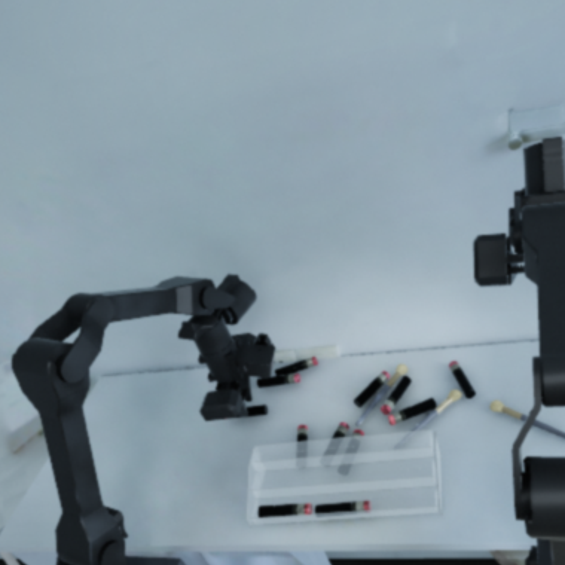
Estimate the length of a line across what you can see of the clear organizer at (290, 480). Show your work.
Physical size ≈ 29.5 cm
Opposite edges: (247, 484), (441, 472)
Size in pixels = sqrt((441 - 247)^2 + (484 - 472)^2) = 194 px
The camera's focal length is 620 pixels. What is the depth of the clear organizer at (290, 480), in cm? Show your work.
Distance from the camera = focal length * physical size / size in pixels = 620 * 29.5 / 194 = 94.3 cm
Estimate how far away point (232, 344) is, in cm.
101.0
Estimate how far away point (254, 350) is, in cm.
103.0
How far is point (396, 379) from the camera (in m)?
1.096
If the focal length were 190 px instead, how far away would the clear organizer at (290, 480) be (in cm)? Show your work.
Distance from the camera = focal length * physical size / size in pixels = 190 * 29.5 / 194 = 28.9 cm
